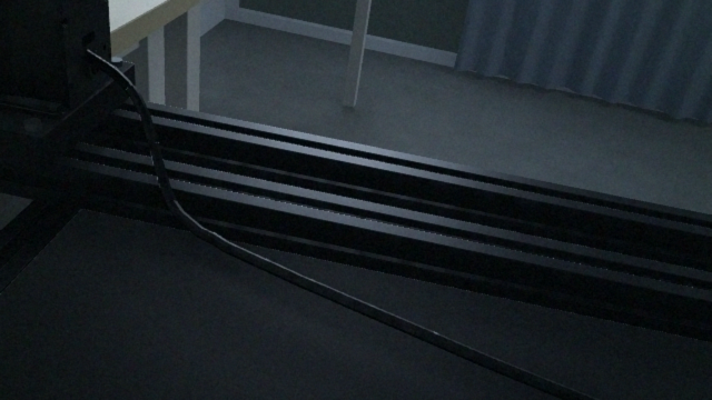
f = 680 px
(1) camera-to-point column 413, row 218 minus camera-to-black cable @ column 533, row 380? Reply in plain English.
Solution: Roughly 9.1 cm.
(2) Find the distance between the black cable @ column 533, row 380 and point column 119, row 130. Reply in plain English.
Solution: It comes to 32.3 cm.
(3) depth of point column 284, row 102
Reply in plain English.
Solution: I'd say 228.5 cm.
